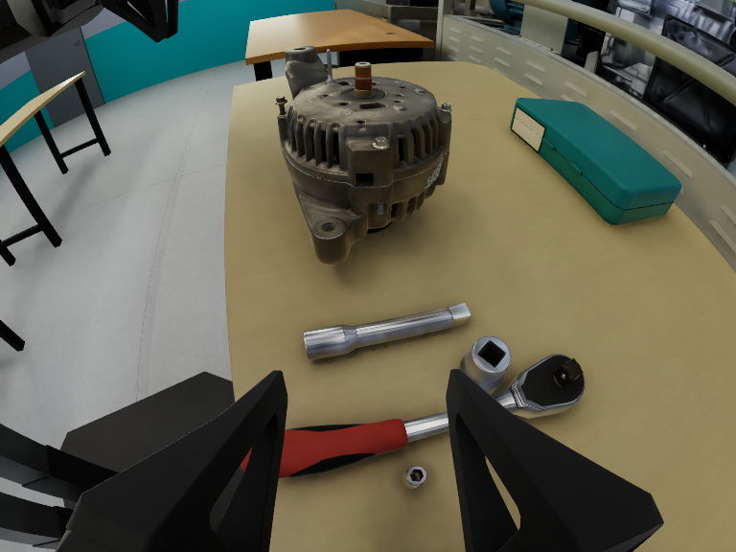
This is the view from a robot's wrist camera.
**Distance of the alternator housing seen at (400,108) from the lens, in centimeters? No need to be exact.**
around 22cm

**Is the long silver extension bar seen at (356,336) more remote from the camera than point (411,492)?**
yep

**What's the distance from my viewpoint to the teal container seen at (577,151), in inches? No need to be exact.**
around 14in

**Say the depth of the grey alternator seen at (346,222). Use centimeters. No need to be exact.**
around 25cm

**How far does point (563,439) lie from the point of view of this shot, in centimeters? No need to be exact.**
around 19cm

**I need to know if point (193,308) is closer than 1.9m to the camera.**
yep

